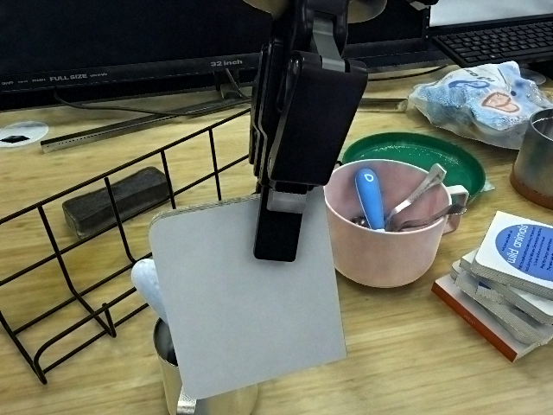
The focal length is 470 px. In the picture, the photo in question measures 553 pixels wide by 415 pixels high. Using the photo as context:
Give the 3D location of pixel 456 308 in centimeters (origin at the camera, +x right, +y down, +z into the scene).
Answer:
(17.4, 9.7, 45.7)

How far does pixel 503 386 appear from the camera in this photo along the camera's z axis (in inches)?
15.58

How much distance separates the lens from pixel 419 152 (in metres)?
0.692

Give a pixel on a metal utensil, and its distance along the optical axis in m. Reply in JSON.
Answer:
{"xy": [460, 209], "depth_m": 0.424}

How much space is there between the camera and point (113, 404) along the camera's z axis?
389 millimetres

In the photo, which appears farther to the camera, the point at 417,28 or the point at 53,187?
the point at 417,28

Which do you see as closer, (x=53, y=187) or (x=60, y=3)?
(x=53, y=187)

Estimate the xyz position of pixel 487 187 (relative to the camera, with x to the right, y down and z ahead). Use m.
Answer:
(0.279, -0.027, 0.623)

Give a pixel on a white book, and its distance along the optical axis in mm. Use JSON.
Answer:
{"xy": [199, 264], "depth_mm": 238}

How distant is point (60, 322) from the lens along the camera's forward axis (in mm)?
458

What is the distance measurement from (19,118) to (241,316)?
73.7cm

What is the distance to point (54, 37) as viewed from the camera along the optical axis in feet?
2.391

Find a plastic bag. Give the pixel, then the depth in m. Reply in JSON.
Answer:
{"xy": [486, 106], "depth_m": 0.659}

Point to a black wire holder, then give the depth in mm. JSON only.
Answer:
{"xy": [41, 377], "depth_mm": 388}

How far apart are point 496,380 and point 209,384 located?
27.3 cm

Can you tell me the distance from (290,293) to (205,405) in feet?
0.472

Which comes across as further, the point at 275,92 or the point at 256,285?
the point at 256,285

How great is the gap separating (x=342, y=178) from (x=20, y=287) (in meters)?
0.361

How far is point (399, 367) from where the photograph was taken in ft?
1.351

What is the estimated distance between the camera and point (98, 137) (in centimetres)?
73.9

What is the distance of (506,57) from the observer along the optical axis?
2.715 feet
